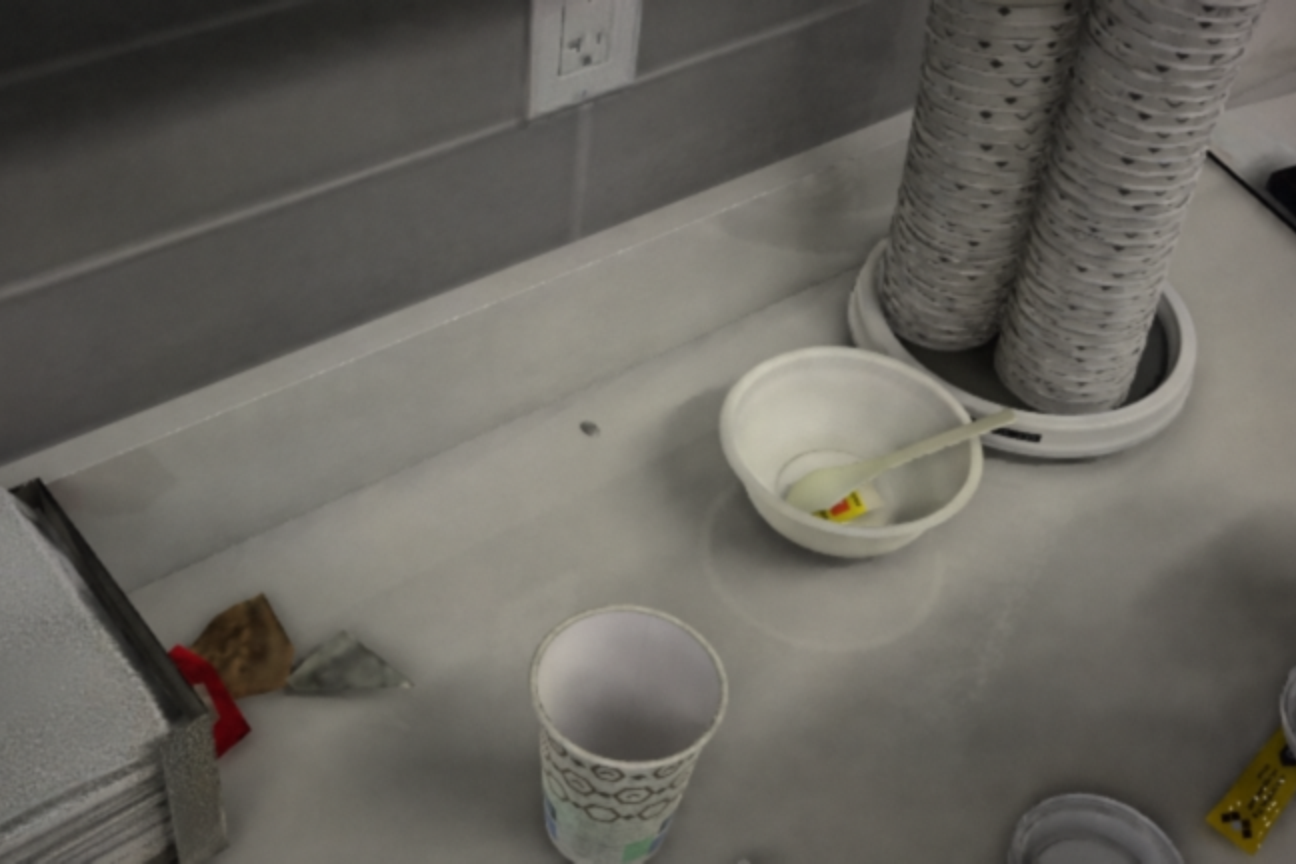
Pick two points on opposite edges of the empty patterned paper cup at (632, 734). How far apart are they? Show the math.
True span ≈ 7.9 cm
Opposite edges: (540, 734), (715, 734)
Apparent span = 715 − 540 = 175 px
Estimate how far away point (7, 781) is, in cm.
70.7
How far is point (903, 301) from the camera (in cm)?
108.9
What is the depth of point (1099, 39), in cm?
92.4
